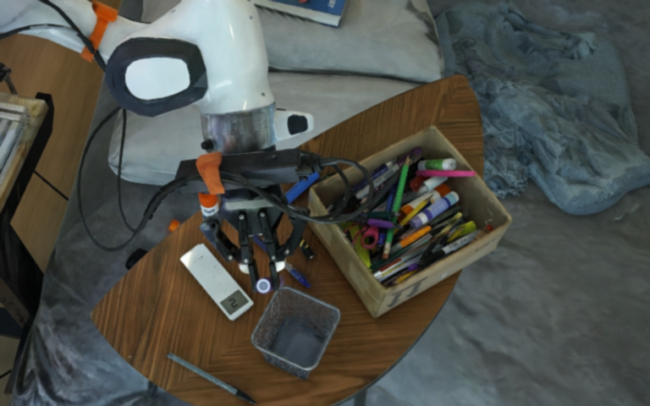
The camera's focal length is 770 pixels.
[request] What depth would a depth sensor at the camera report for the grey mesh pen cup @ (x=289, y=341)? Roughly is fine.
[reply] approx. 1.1 m
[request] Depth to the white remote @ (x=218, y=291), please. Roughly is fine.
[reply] approx. 1.2 m
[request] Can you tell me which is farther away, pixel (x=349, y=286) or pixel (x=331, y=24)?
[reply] pixel (x=331, y=24)
